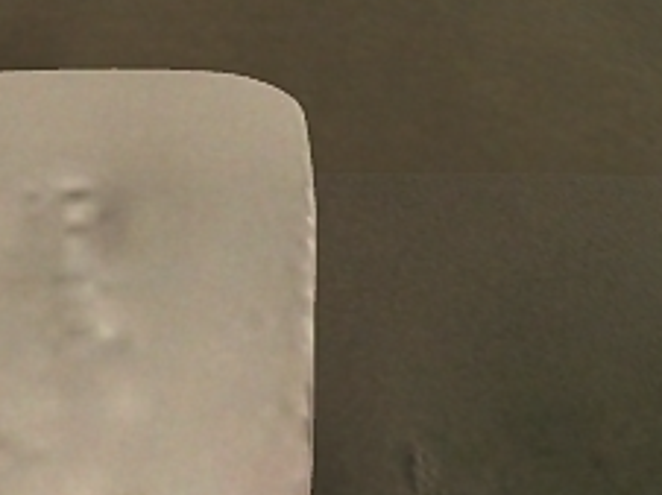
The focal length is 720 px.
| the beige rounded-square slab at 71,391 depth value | 15.3 centimetres |
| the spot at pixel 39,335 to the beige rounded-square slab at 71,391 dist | 1.7 centimetres |
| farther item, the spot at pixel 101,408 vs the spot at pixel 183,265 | the spot at pixel 183,265 |
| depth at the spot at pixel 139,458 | 14.7 centimetres |
